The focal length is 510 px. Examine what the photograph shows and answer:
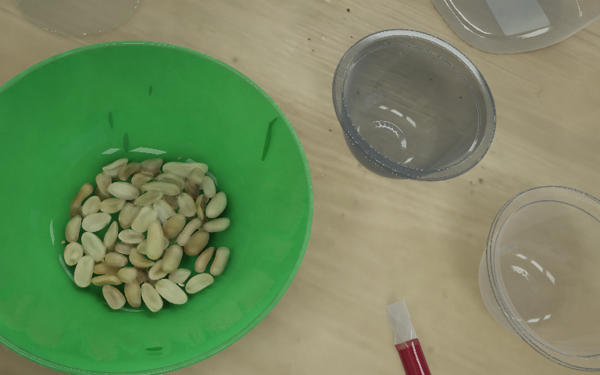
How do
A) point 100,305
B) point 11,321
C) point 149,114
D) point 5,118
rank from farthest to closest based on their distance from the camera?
point 149,114
point 100,305
point 5,118
point 11,321

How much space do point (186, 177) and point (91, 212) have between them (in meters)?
0.054

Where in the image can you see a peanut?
[169, 181]

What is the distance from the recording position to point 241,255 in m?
0.276

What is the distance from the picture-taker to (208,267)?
277mm

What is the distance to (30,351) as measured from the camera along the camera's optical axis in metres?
0.192

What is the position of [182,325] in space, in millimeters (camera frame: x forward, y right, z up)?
(253, -59, -69)

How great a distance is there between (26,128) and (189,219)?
0.307 feet

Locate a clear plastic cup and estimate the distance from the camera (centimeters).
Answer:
(389, 94), 33.6 centimeters

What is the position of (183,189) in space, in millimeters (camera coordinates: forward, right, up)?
(291, -67, -1)

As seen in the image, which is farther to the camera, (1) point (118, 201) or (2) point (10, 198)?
(1) point (118, 201)

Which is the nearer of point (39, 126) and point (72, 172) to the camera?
point (39, 126)

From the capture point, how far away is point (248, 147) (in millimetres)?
278

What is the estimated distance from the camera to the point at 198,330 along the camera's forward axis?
0.243 metres

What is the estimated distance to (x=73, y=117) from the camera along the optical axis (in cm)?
26.5

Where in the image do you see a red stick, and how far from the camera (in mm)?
(412, 358), 272 mm

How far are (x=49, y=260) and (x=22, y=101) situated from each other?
80 mm

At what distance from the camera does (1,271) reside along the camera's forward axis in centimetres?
22.7

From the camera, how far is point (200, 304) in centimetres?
26.4

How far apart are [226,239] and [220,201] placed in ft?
0.070
